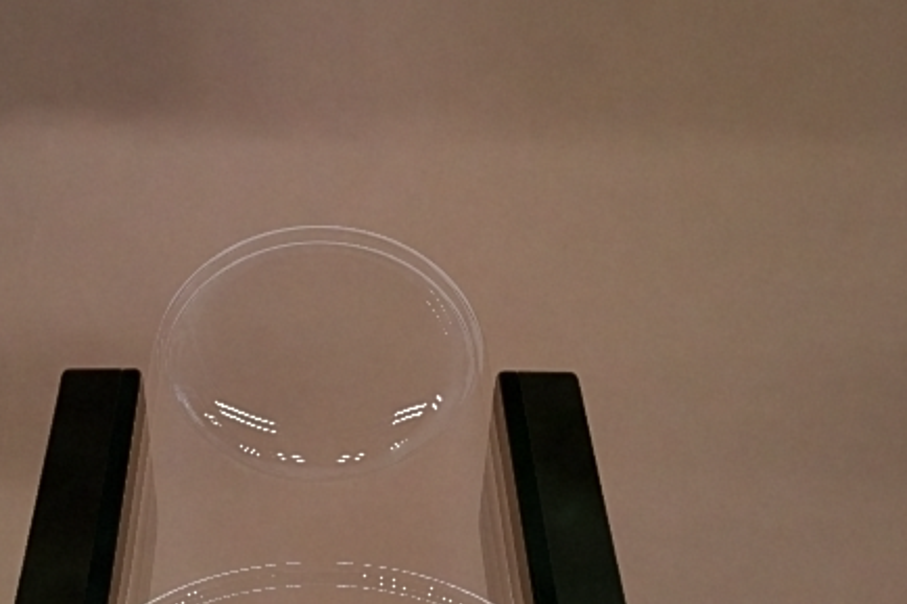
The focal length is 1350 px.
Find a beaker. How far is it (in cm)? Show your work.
Position in the image: (318, 356)
Endpoints: (131, 514), (509, 514)
Span in the image = 509 - 131 = 378 px
True span ~ 3.1 cm
Distance = focal length * true span / span in the image = 1350 * 3.1 / 378 = 11.1 cm
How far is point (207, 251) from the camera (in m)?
0.186
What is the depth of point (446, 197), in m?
0.181
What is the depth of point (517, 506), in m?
0.109
